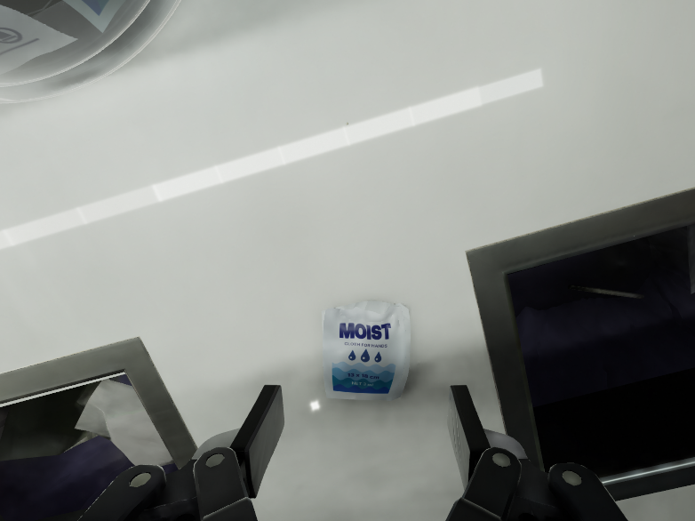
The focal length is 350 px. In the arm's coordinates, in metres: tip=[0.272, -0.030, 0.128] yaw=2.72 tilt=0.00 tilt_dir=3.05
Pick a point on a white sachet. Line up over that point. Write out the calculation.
White sachet: at (368, 333)
Spot straight below the gripper: (369, 356)
Offset right in the picture ≈ -0.001 m
Offset up in the picture ≈ 0.014 m
Picture right, in the arm's axes = (cos(yaw), sin(yaw)) = (cos(2.72), sin(2.72)) = (-0.912, 0.409)
Picture up, in the arm's axes = (-sin(yaw), cos(yaw)) = (-0.409, -0.912)
Move = offset right × picture right + offset up × picture up = -0.001 × (-0.912, 0.409) + 0.014 × (-0.409, -0.912) = (-0.005, -0.013) m
Target = tip + move = (0.272, -0.030) + (-0.005, -0.013) = (0.267, -0.043) m
Length of the move = √((-0.005)² + (-0.013)²) = 0.014 m
Lined up to begin with (within 0.02 m)? 0.014 < 0.02, so yes
